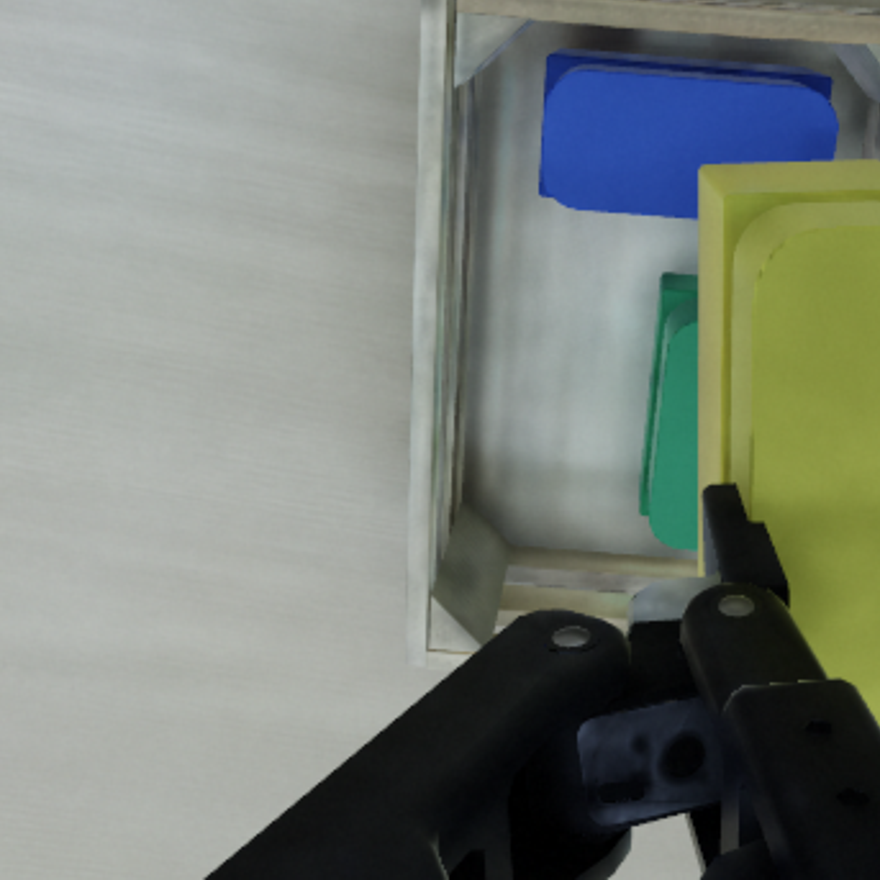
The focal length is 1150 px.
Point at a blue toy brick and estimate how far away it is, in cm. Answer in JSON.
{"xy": [647, 137], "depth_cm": 23.5}
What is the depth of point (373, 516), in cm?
33.6
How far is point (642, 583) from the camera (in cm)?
32.4
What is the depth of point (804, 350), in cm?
14.6
